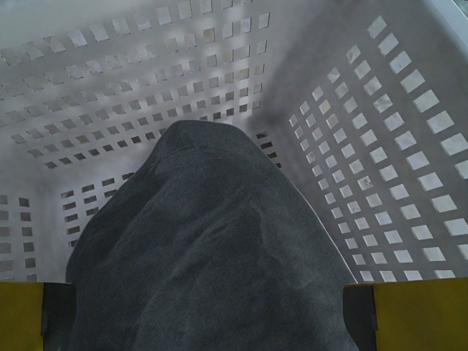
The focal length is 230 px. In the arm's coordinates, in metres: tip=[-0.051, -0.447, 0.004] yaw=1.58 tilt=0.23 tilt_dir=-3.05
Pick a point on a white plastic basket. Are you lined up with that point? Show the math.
White plastic basket: pixel (303, 25)
Going straight down, the gripper lands at: (210, 292)
Error right in the picture ≈ 0.052 m
Error up in the picture ≈ 0.143 m
Picture right, in the arm's axes = (cos(yaw), sin(yaw)) = (cos(1.58), sin(1.58)) = (-0.009, 1.000)
Picture up, in the arm's axes = (-sin(yaw), cos(yaw)) = (-1.000, -0.009)
Move = error right · picture right + error up · picture up = 0.052 · (-0.009, 1.000) + 0.143 · (-1.000, -0.009) = (-0.143, 0.051) m
Goal = tip + move = (-0.051, -0.447) + (-0.143, 0.051) = (-0.194, -0.396) m
Distance to move = √((-0.143)² + 0.051²) = 0.152 m
Lined up (within 0.02 m)? 0.152 ≥ 0.02, so no
